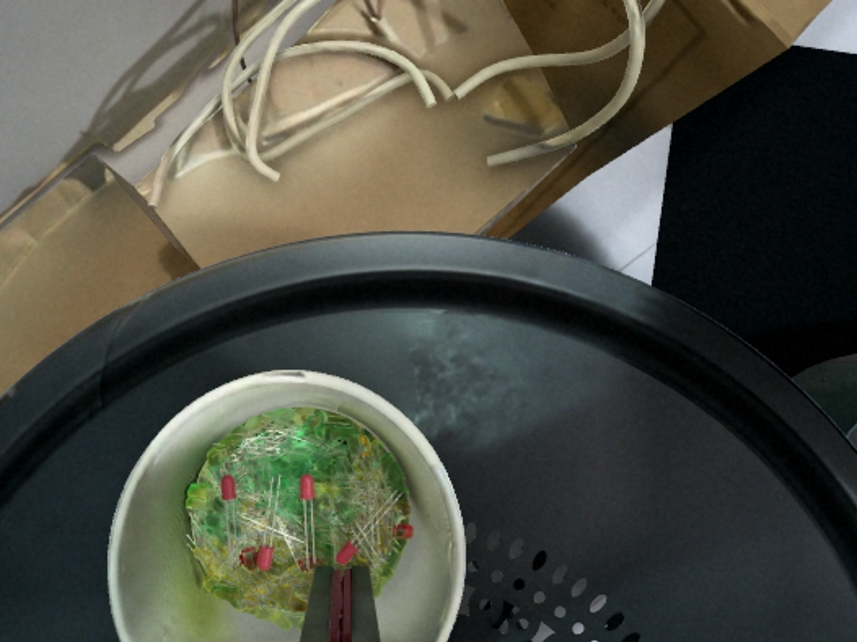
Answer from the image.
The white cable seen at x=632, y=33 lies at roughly 32.7 centimetres from the camera.
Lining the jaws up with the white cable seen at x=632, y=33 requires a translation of 14.1 centimetres to the right and 21.8 centimetres up.
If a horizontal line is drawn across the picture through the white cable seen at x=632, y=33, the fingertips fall below it.
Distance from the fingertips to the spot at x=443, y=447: 10.4 centimetres.
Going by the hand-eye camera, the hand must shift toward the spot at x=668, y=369 up.
